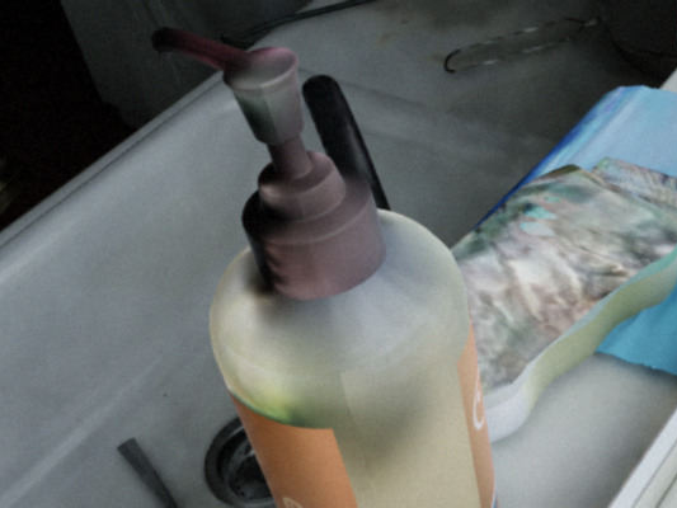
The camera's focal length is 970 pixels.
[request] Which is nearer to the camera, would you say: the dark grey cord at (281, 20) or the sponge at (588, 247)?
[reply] the sponge
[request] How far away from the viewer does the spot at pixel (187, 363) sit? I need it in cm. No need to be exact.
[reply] around 101 centimetres
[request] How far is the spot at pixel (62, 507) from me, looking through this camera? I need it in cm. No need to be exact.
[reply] around 90 centimetres
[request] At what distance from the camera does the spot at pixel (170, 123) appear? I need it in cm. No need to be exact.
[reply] around 97 centimetres
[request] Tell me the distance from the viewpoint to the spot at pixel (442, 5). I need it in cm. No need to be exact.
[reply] around 108 centimetres
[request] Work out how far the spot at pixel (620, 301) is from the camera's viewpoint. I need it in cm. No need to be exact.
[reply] around 34 centimetres
